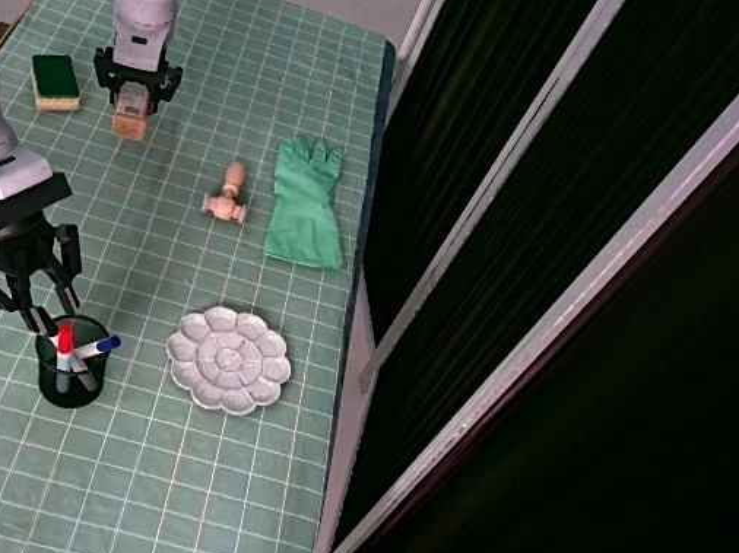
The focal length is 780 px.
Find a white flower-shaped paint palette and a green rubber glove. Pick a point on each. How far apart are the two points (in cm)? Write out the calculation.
White flower-shaped paint palette: pixel (225, 355), depth ≈ 112.4 cm
Green rubber glove: pixel (291, 232), depth ≈ 129.2 cm
Gap in the image plane ≈ 21.3 cm
Depth gap = 129.2 − 112.4 = 16.8 cm
Distance = √(gap in the image plane² + depth gap²) = √(21.3² + 16.8²) = 27.1 cm
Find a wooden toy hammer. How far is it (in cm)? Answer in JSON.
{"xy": [234, 181], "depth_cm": 129.8}
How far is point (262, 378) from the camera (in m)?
1.112
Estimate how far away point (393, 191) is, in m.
1.941
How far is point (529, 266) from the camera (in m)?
1.047
